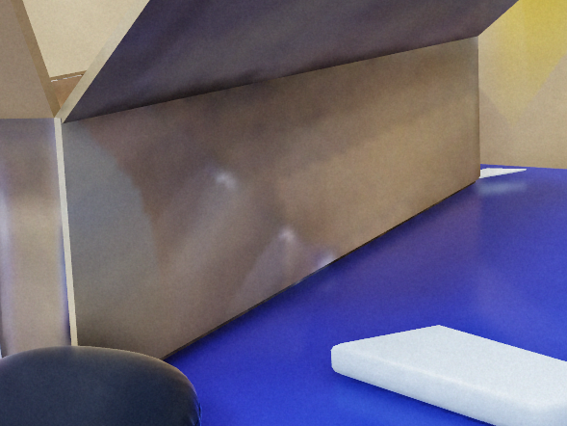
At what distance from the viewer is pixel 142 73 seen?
0.12m

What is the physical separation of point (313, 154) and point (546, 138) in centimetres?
17.6

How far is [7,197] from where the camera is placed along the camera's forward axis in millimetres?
135

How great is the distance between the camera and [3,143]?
0.435 feet

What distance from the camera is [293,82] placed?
6.65 inches

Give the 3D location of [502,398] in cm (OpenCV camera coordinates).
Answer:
(3.8, 3.3, 11.2)

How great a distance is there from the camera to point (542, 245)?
0.20 metres

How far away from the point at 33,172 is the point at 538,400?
104 mm

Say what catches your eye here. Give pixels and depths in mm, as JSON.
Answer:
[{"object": "white eraser", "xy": [512, 391], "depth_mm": 112}]

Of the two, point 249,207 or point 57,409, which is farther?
point 249,207

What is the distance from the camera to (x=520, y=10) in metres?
0.30

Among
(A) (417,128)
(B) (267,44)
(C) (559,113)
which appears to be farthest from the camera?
(C) (559,113)

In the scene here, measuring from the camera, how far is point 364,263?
0.647 ft

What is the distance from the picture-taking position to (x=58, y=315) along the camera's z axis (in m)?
0.13

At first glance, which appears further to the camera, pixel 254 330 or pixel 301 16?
pixel 254 330

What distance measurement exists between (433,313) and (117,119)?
9.0 cm

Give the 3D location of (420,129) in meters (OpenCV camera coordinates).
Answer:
(0.049, -0.030, 0.227)

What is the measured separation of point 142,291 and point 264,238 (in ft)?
0.13
